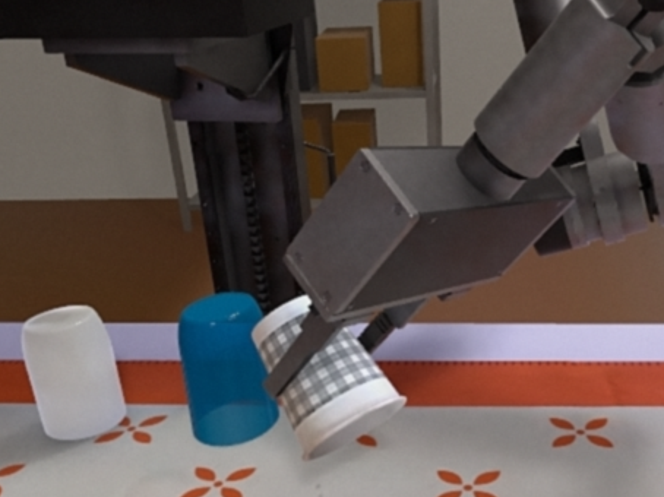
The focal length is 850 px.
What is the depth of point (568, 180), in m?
0.617
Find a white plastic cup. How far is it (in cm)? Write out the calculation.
Pixel: (75, 377)
Opposite edges: (57, 308), (89, 436)
Apparent size = sqrt((89 - 57)^2 + (436 - 308)^2) = 132 px
Actual size ≈ 10.4 cm
Depth = focal length * actual size / apparent size = 850 * 10.4 / 132 = 67.0 cm
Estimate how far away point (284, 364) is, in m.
0.502
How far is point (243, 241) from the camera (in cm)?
117.5
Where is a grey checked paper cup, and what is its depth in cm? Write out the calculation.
Pixel: (325, 399)
Opposite edges: (294, 432), (375, 365)
Apparent size = sqrt((375 - 294)^2 + (432 - 365)^2) = 105 px
Actual size ≈ 6.4 cm
Depth = focal length * actual size / apparent size = 850 * 6.4 / 105 = 51.8 cm
